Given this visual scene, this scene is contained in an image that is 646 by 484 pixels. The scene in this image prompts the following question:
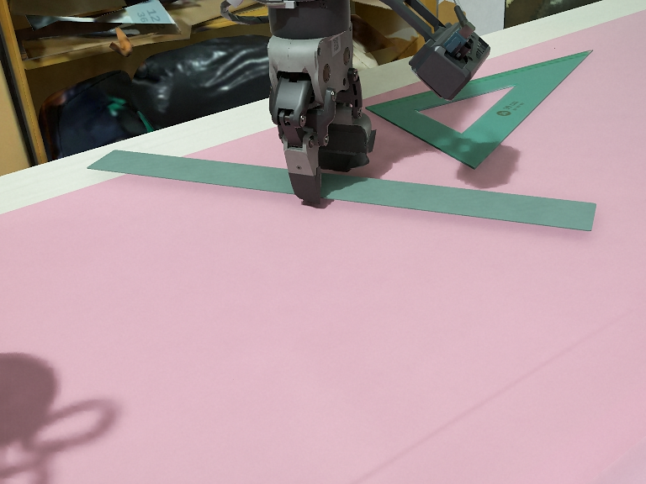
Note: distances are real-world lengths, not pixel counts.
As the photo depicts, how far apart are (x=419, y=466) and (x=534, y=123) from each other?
1.430ft

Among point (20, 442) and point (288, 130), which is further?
point (288, 130)

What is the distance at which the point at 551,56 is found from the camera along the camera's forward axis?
2.821 feet

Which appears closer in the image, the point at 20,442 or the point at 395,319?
the point at 20,442

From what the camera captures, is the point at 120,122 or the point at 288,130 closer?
the point at 288,130

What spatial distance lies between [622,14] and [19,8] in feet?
3.96

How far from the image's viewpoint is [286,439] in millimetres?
361

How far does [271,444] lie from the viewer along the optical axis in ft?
1.18

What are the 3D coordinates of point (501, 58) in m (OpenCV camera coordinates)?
(0.210, -0.215, 0.870)

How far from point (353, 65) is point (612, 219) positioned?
1.86 m

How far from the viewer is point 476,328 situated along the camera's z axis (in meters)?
0.43

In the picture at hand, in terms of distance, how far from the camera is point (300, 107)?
0.51 meters

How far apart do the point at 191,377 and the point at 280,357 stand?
1.98 inches

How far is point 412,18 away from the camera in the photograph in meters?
0.49

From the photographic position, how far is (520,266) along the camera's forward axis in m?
0.48

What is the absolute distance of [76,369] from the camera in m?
0.42

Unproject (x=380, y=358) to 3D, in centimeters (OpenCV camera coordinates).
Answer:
(3.2, 6.4, 41.0)
